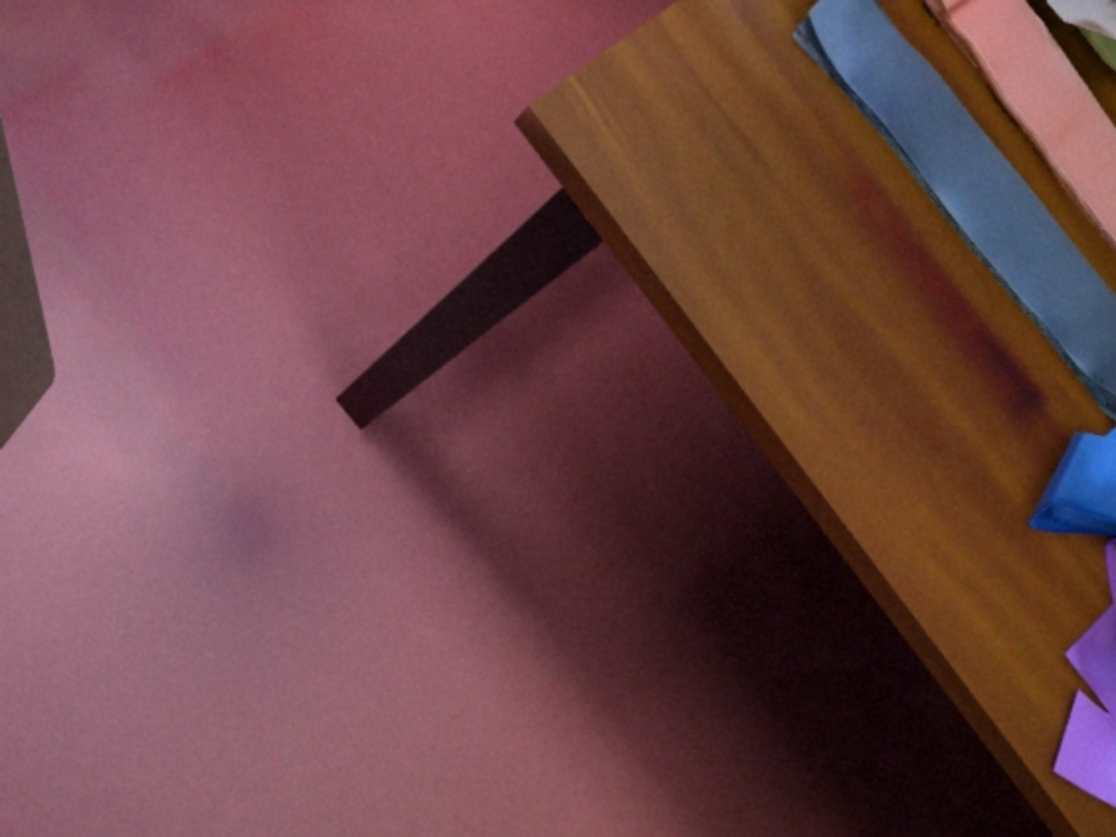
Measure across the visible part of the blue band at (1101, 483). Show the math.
Physical size ≈ 5.7 cm
Edge pixels: (1097, 533), (1106, 437)
Size in pixels = sqrt((1106 - 1097)^2 + (533 - 437)^2) = 96 px
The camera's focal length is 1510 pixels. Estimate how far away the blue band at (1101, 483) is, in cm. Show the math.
Depth = focal length * physical size / size in pixels = 1510 * 5.7 / 96 = 89.7 cm
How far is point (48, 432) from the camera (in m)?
1.365
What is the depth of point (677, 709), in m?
1.562
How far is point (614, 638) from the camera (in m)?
1.546
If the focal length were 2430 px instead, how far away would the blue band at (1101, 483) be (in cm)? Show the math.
Depth = focal length * physical size / size in pixels = 2430 * 5.7 / 96 = 144.3 cm
